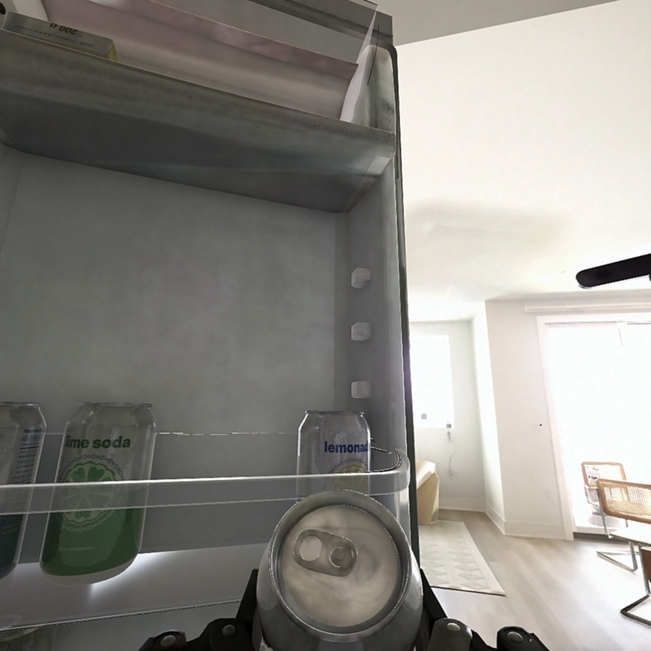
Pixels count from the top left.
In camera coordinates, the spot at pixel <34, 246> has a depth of 34.5 centimetres.
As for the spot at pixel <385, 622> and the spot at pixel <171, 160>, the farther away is the spot at pixel <171, 160>.
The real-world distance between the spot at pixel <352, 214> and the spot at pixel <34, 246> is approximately 34.0 centimetres.
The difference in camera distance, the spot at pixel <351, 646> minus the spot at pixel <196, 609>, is -20.3 centimetres.
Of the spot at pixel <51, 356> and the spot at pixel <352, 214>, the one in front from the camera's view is the spot at pixel <51, 356>.
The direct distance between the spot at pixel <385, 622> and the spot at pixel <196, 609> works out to 29.1 centimetres.
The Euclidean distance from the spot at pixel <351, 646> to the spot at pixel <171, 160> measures 41.0 centimetres.
